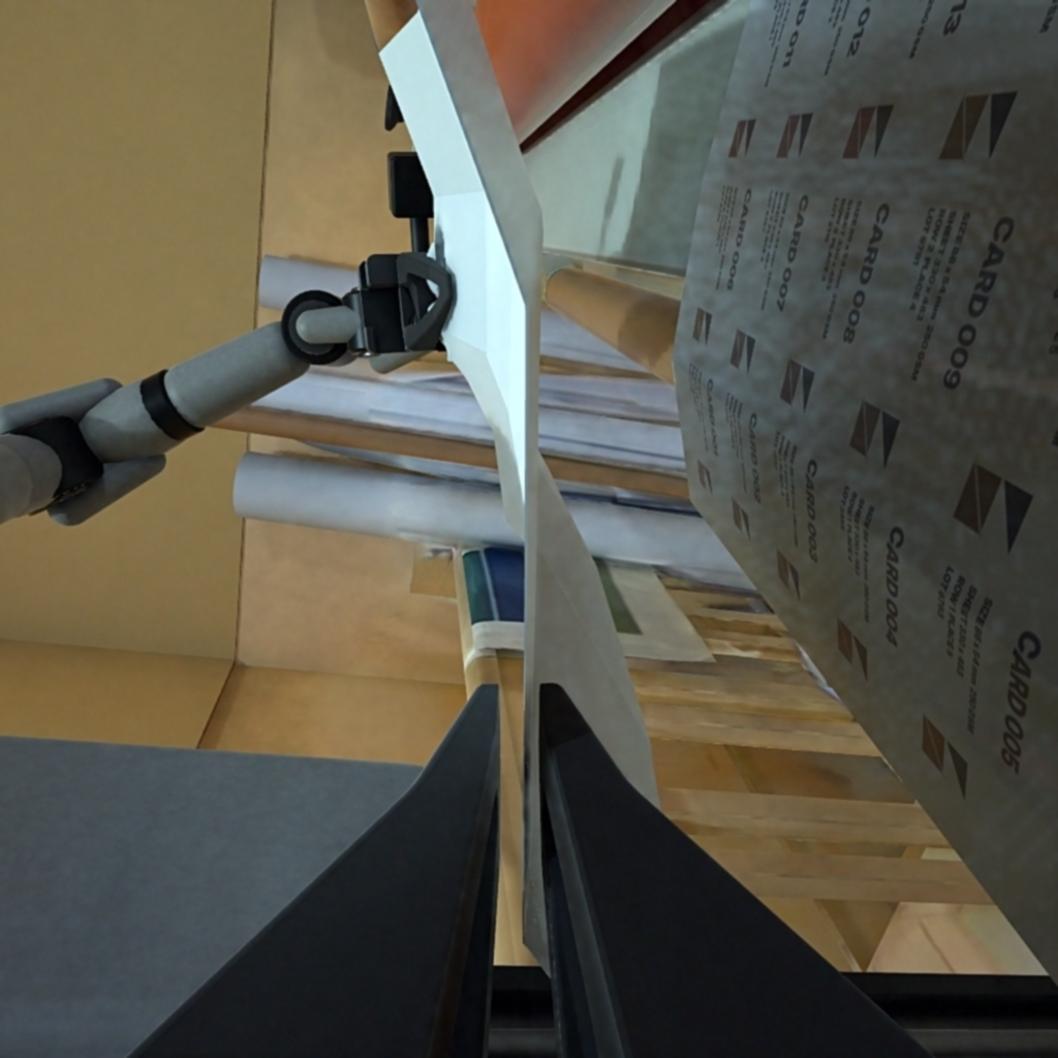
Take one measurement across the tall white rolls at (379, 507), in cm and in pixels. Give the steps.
Physical size ≈ 15.1 cm
Edge pixels: (376, 536), (385, 471)
Size in the image = √((385 - 376)² + (536 - 471)²) = 66 px
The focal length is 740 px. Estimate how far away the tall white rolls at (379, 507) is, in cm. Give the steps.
Depth = focal length · physical size / size in the image = 740 · 15.1 / 66 = 169.3 cm
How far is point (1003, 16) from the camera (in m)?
0.198
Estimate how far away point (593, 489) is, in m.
1.802
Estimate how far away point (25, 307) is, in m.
1.595
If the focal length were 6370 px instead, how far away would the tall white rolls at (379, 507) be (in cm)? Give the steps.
Depth = focal length · physical size / size in the image = 6370 · 15.1 / 66 = 1457.4 cm
